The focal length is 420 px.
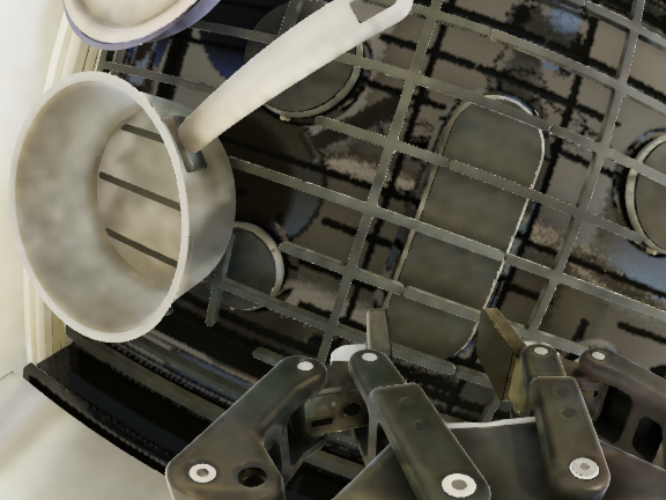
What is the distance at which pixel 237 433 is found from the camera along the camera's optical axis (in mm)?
85

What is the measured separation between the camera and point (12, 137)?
0.35m

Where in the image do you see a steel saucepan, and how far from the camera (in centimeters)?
[63, 145], 30.7 centimeters

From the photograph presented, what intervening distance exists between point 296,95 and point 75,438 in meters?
0.37

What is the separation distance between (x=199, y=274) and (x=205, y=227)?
0.04 meters

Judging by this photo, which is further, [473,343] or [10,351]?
[10,351]

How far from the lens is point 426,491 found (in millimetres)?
64

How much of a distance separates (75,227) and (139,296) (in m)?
0.09

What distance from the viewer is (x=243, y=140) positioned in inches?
15.25

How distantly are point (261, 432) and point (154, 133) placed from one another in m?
0.32

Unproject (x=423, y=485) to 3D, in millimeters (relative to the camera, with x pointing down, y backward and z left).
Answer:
(42, -65, -15)

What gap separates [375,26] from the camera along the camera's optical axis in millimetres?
178

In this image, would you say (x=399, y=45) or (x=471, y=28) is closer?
(x=471, y=28)

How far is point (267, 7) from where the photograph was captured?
0.35 metres

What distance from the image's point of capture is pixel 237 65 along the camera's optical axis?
0.37 meters

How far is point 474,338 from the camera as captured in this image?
0.38m

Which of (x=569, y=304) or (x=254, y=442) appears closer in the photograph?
(x=254, y=442)

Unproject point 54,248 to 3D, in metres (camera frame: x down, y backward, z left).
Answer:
(0.001, -0.317, 0.245)
